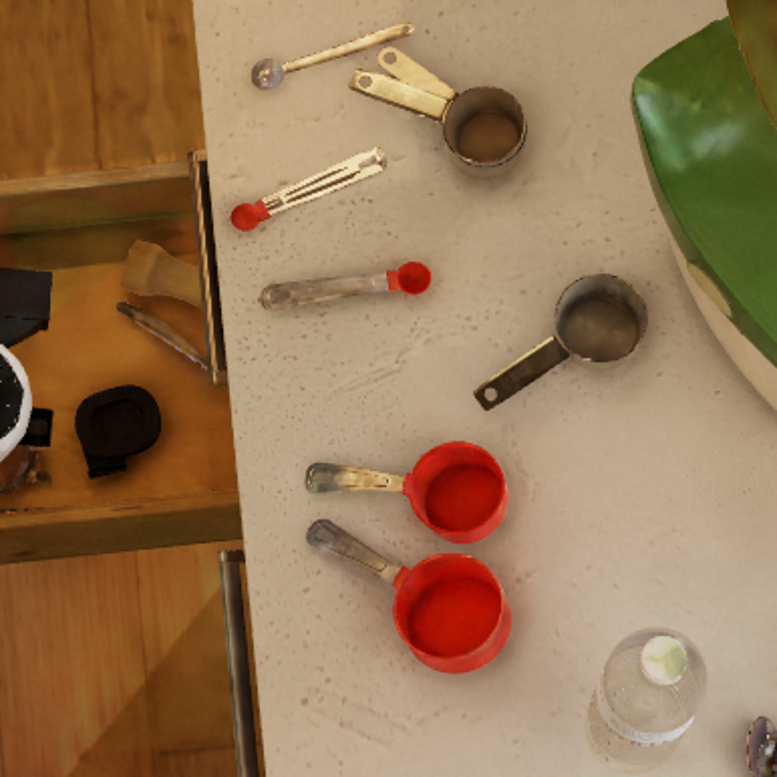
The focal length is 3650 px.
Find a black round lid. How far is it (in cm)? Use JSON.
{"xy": [125, 419], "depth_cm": 273.3}
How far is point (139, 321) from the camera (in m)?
2.753
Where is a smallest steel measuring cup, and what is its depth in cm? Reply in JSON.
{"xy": [472, 127], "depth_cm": 247.3}
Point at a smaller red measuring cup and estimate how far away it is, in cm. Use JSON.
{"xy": [459, 494], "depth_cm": 240.5}
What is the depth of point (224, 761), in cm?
329.3
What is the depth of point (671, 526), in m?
2.402
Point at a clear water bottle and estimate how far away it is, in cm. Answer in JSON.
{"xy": [649, 715], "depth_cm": 220.4}
